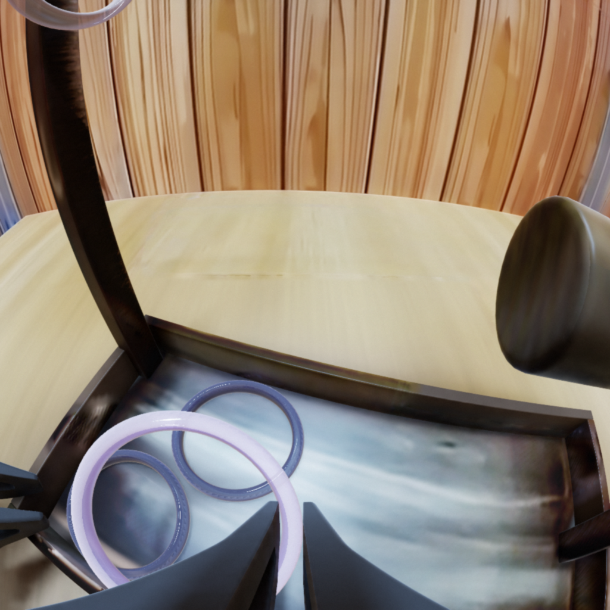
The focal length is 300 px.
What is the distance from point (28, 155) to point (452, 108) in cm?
74.1

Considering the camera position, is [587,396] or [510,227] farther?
[510,227]

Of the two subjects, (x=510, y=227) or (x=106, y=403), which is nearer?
(x=106, y=403)

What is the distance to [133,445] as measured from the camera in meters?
0.135

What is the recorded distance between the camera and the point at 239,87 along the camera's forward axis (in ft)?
1.098

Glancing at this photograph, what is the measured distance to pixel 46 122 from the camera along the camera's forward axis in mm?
69

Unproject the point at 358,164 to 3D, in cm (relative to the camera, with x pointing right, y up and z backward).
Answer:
(8.1, 21.3, -42.1)

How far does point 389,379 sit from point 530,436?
0.107m

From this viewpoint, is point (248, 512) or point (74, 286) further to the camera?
point (74, 286)

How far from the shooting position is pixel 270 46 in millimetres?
294

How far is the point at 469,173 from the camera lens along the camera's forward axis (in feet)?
1.365

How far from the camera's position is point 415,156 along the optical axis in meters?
0.405

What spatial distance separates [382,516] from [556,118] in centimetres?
59.8

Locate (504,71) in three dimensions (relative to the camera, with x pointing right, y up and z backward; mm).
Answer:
(295, 344, -283)

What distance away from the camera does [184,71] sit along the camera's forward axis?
309mm

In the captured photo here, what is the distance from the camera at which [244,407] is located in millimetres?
160

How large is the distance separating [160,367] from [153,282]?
111 millimetres

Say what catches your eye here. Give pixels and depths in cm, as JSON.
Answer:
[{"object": "dark slate-blue bangle", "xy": [174, 548], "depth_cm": 9.2}, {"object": "lavender bangle bracelet", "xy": [109, 575], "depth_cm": 4.8}]
